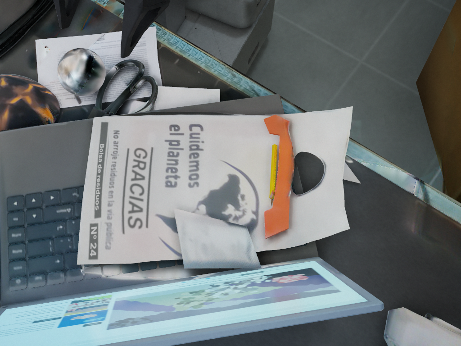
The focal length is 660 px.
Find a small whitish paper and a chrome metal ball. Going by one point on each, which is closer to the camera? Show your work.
Small whitish paper: at (232, 251), depth ~ 67.8 cm
Chrome metal ball: at (79, 63), depth ~ 76.2 cm
Compare the depths: 67.8 < 76.2
Closer to the camera: small whitish paper
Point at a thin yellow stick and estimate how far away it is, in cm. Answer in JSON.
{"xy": [273, 155], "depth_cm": 73.3}
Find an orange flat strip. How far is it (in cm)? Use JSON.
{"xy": [284, 182], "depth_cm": 71.7}
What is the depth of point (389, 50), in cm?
216.4
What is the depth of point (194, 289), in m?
0.618
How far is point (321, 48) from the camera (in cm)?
216.0
